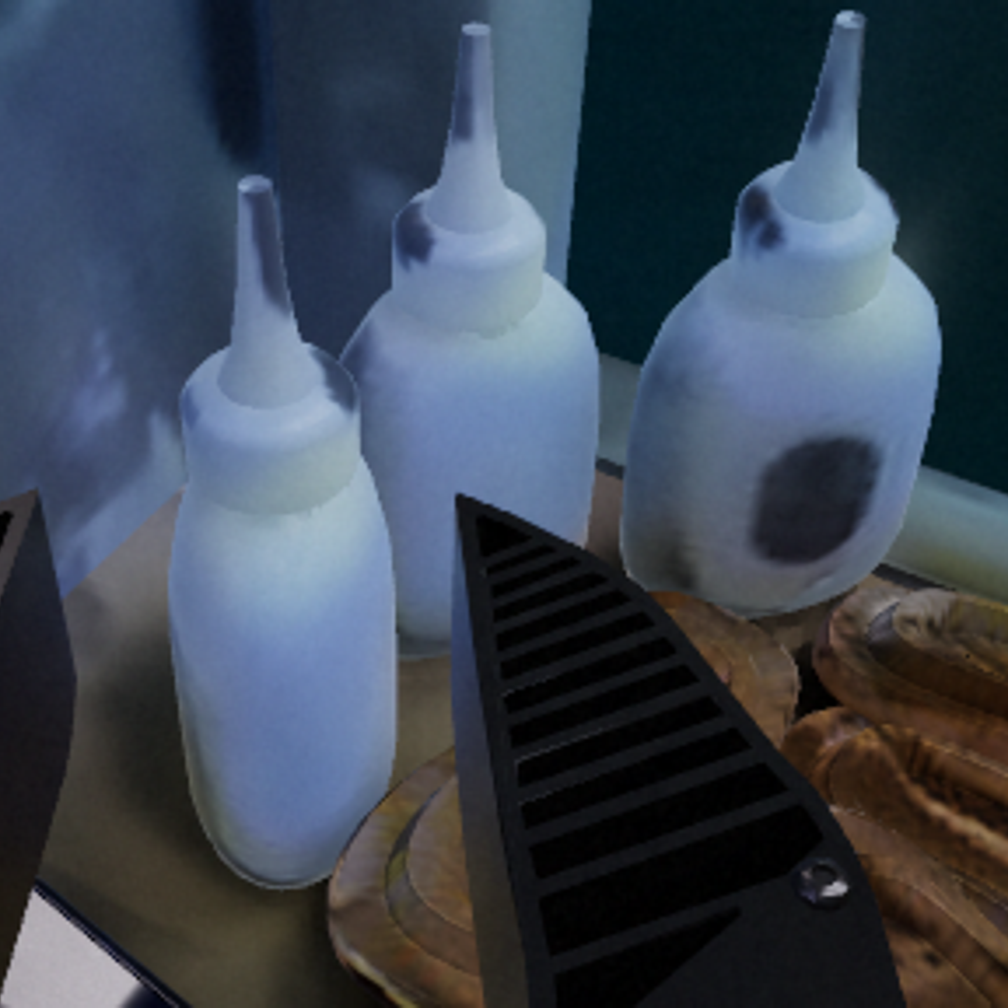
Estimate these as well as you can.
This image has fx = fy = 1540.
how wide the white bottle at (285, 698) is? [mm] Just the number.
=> 27
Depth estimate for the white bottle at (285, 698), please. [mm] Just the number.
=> 187
